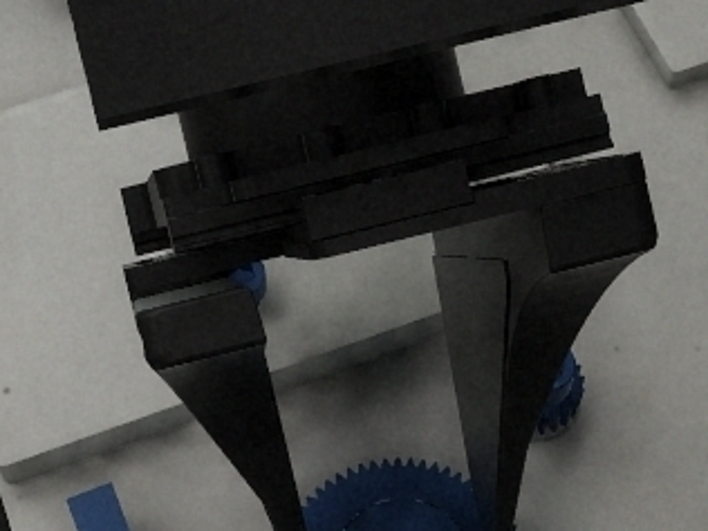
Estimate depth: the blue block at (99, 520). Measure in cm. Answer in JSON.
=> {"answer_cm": 38.8}
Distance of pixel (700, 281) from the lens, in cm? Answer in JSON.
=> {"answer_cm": 44.9}
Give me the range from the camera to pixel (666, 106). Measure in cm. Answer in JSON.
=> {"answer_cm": 47.6}
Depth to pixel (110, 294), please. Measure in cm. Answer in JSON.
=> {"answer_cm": 43.2}
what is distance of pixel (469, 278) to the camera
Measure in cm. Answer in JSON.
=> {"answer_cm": 34.7}
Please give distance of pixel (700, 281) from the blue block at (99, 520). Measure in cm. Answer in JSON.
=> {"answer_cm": 17.6}
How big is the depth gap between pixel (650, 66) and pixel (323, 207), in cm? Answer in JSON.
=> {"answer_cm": 20.4}
